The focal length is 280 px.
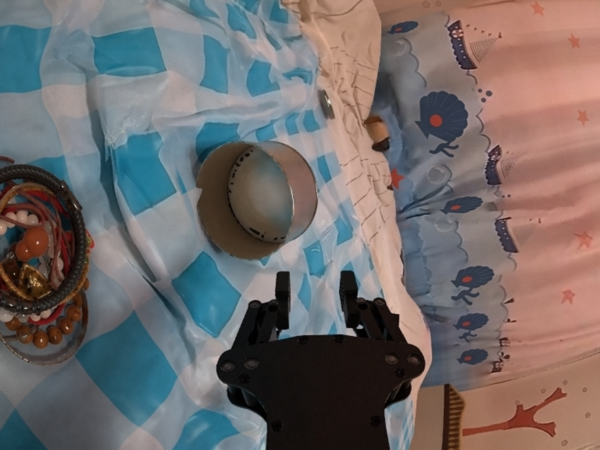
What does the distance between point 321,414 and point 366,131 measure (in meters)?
0.986

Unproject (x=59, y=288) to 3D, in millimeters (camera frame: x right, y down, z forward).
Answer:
(-123, 33, 103)

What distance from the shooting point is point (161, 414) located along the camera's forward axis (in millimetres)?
136

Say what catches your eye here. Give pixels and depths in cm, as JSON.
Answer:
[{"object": "thin metal bangle", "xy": [83, 295], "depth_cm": 12.6}, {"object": "dark braided bangle", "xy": [36, 305], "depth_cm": 8.6}, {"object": "brown bead bracelet", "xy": [73, 316], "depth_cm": 11.8}, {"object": "metal tin", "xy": [273, 191], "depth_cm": 26.2}, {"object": "dark red cord necklace", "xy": [30, 249], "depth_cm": 8.9}, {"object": "thin braided cord bracelet", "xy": [29, 185], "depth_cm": 9.7}]

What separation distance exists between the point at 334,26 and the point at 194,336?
35.35 inches

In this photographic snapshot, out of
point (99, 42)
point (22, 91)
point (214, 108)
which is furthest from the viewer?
point (214, 108)

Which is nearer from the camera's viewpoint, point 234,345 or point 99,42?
point 234,345

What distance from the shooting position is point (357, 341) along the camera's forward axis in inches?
4.59

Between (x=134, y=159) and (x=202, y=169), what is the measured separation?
2.69 inches

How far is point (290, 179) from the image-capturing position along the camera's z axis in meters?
0.204

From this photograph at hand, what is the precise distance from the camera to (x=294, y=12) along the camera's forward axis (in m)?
0.547

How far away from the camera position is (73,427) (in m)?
0.084

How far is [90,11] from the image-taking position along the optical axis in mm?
136

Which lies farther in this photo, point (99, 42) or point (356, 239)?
point (356, 239)

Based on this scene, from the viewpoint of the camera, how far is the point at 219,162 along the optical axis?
9.77 inches

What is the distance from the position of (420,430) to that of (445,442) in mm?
168

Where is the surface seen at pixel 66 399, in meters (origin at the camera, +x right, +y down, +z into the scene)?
(-0.125, 0.094, 0.091)

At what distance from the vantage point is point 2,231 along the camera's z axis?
3.12 inches
